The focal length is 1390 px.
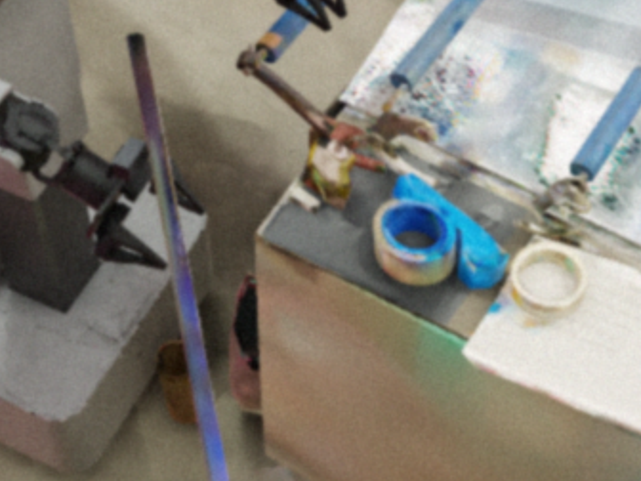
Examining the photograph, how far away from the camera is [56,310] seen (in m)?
2.39

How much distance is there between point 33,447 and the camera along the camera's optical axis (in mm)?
2386

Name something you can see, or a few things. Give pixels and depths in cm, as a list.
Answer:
- white rectangular slab (588, 365): 169.7 cm
- large machine (510, 478): 192.2 cm
- blue tape dispenser (405, 264): 174.7 cm

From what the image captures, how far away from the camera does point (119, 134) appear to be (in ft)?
9.64

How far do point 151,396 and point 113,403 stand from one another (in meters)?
0.18

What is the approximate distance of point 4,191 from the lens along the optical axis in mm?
2150

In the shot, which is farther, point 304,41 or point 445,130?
point 304,41

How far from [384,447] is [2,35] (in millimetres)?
815

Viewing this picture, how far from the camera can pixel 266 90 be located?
301.2cm

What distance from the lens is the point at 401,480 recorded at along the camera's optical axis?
6.979 feet

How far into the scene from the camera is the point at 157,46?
10.137 ft

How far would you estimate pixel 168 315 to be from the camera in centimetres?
248.7

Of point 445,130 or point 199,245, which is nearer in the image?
point 445,130

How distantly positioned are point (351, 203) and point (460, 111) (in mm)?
219

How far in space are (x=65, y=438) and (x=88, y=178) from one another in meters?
0.82

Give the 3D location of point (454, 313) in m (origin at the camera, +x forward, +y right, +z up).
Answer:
(1.751, 0.169, -0.092)

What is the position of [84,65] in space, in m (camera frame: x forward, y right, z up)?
(3.056, -0.522, 0.387)
